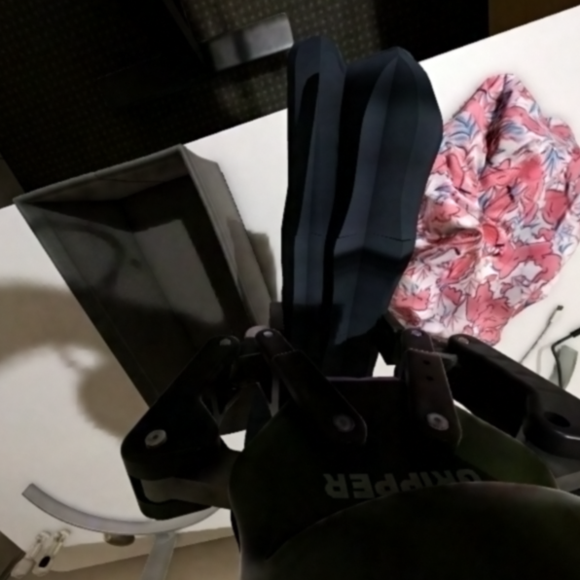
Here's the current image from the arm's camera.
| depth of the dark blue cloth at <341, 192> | 12 centimetres |
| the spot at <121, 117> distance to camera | 99 centimetres |
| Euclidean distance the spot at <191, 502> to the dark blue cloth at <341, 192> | 12 centimetres |
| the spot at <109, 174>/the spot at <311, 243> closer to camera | The spot at <311, 243> |
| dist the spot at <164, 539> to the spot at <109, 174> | 71 centimetres |
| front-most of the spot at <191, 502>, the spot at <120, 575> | The spot at <191, 502> |
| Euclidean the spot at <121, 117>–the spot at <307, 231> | 122 centimetres |
